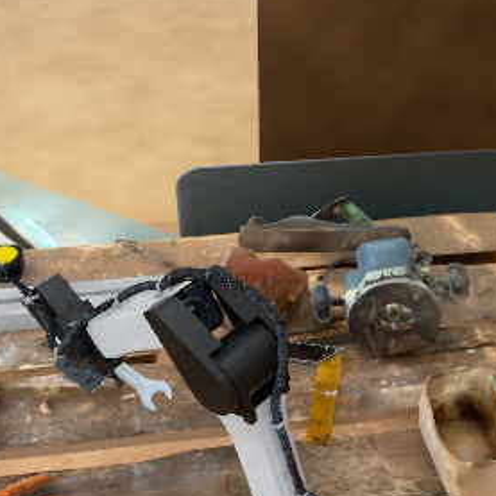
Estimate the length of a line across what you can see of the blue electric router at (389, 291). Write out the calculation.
Real size ≈ 18.8 cm
Edge pixels: (358, 263), (435, 333)
Size in the image = √((435 - 358)² + (333 - 263)²) = 104 px
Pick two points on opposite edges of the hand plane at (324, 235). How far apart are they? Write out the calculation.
Real size ≈ 9.6 cm
Edge pixels: (324, 206), (324, 252)
Size in the image = 252 - 206 = 46 px
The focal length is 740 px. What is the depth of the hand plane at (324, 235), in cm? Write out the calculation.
Depth = focal length · real size / size in the image = 740 · 9.6 / 46 = 154.4 cm
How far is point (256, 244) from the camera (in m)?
1.44
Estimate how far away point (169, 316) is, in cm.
69.6
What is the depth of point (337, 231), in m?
1.42
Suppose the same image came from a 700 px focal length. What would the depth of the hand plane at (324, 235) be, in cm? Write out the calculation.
Depth = focal length · real size / size in the image = 700 · 9.6 / 46 = 146.1 cm
